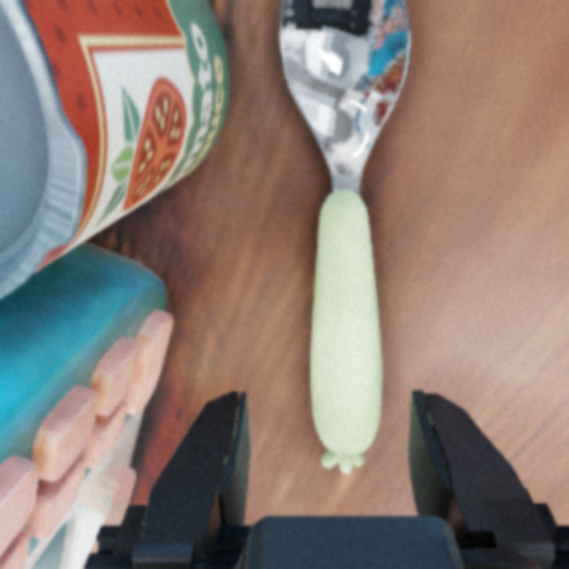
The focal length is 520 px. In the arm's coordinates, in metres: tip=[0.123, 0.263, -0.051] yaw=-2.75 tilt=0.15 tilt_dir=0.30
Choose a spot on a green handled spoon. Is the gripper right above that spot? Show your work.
Green handled spoon: pixel (349, 87)
Going straight down, the gripper lands at: (336, 383)
Error right in the picture ≈ 0.000 m
Error up in the picture ≈ 0.084 m
Picture right, in the arm's axes = (cos(yaw), sin(yaw)) = (cos(-2.75), sin(-2.75)) = (-0.924, -0.382)
Picture up, in the arm's axes = (-sin(yaw), cos(yaw)) = (0.382, -0.924)
Move = error right × picture right + error up × picture up = 0.000 × (-0.924, -0.382) + 0.084 × (0.382, -0.924) = (0.032, -0.078) m
New position = tip + move = (0.123, 0.263) + (0.032, -0.078) = (0.155, 0.185) m
Length of the move = √(0.032² + (-0.078)²) = 0.084 m
Lined up (within 0.02 m)? 0.084 ≥ 0.02, so no
